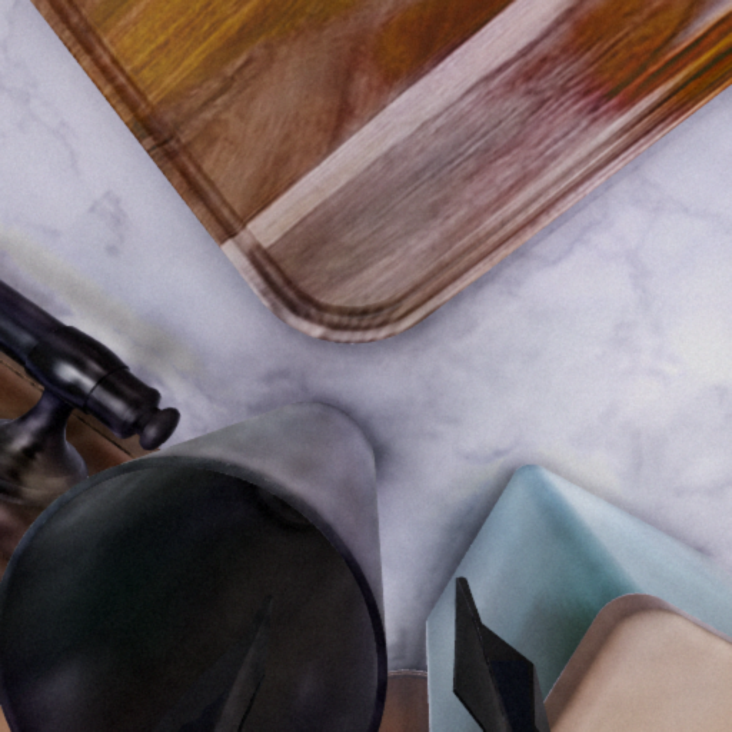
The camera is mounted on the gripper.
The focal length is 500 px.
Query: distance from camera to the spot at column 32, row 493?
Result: 18.4 centimetres
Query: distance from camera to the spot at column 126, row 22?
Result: 24.4 centimetres
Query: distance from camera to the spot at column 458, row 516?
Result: 26.5 centimetres
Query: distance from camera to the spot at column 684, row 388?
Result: 25.0 centimetres
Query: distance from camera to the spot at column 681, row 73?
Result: 22.6 centimetres
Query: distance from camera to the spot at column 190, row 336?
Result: 27.0 centimetres
